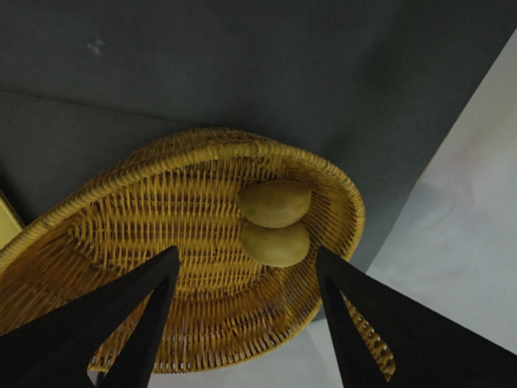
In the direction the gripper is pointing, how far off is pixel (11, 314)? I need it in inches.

0.3in.

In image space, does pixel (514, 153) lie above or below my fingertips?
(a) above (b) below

(a)

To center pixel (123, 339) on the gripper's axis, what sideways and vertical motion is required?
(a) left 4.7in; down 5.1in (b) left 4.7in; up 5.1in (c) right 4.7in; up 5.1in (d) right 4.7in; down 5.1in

(a)

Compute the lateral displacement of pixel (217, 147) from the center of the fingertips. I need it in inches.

Left 0.6in.

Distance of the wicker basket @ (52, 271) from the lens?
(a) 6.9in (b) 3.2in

(a)

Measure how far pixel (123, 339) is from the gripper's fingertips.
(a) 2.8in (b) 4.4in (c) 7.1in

(c)

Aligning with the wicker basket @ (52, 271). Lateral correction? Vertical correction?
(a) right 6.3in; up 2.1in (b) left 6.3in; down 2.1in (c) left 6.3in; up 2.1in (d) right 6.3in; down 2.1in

(b)

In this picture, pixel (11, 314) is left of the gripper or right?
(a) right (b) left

(b)

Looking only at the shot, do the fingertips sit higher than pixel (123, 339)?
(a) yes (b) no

(a)

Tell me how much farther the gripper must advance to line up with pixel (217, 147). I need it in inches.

0.7in.

